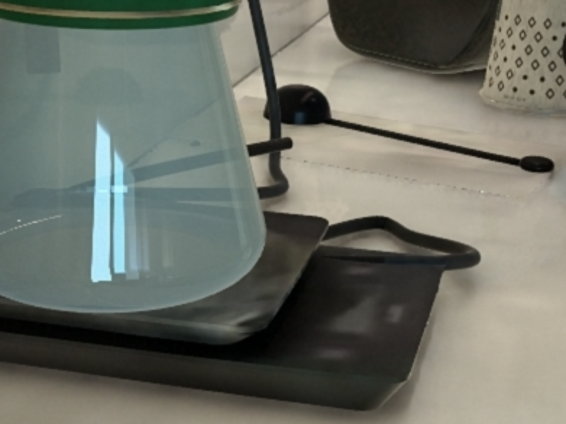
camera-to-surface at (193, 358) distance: 16.5 in
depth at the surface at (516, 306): 20.4 in
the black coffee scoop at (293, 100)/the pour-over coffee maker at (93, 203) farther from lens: the black coffee scoop
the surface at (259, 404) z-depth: 16.7 in
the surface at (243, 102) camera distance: 33.4 in
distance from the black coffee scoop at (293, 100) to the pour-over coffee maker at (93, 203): 15.8 in
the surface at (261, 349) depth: 16.7 in
